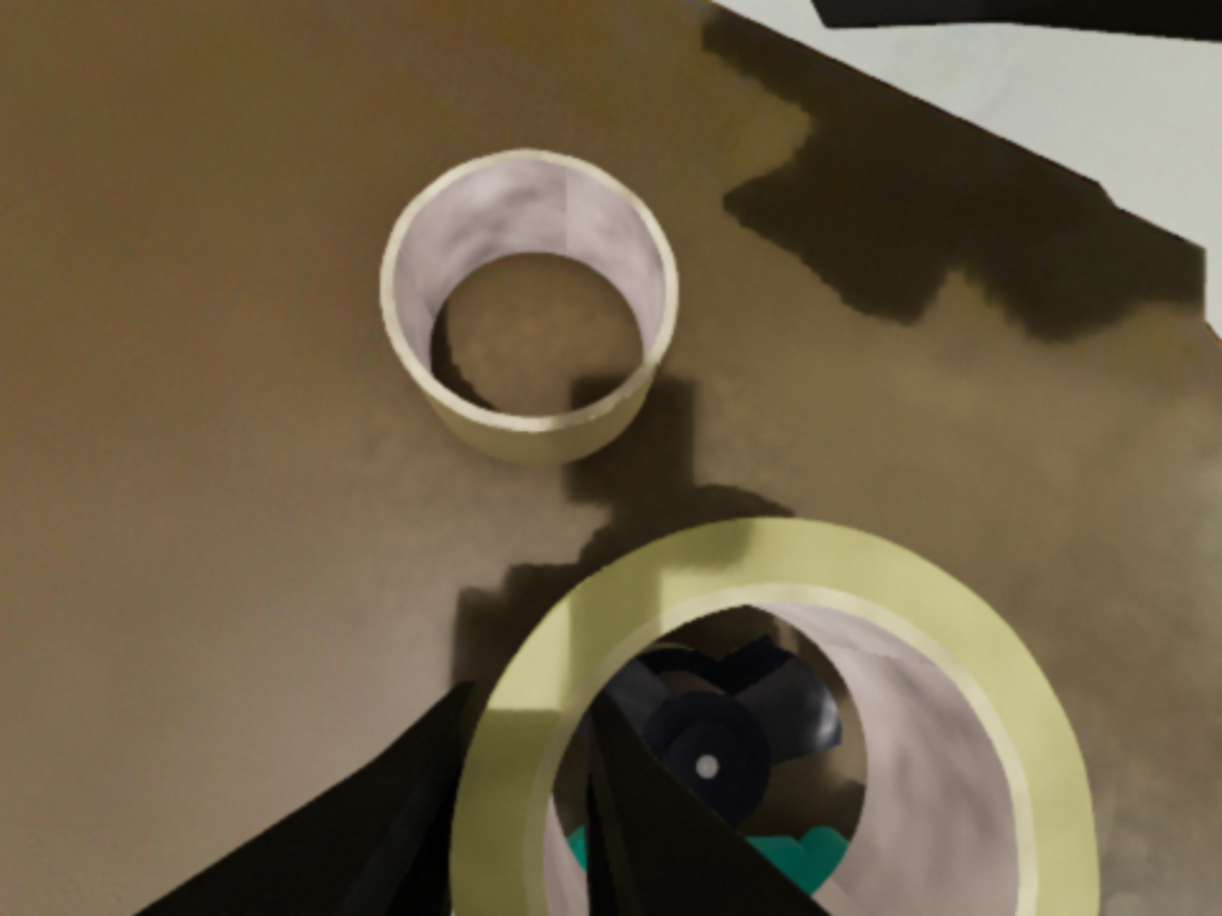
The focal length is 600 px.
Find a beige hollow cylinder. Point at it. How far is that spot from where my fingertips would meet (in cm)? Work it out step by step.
Where the fingertips would meet: pixel (531, 709), depth ≈ 11.3 cm
Beige hollow cylinder: pixel (519, 210), depth ≈ 19.6 cm
Ahead = object depth − fingertip depth = 19.6 − 11.3 = 8.3 cm
Right of the fingertips ≈ -1.4 cm
Down from the fingertips ≈ -13.7 cm
Distance = √(ahead² + right² + down²) = √(8.3² + (-1.4)² + (-13.7)²) = 16.1 cm
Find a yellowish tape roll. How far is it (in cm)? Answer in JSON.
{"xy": [924, 889], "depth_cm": 11.1}
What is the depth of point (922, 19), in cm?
10.5
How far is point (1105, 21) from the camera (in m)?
0.085
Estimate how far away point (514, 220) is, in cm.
20.0
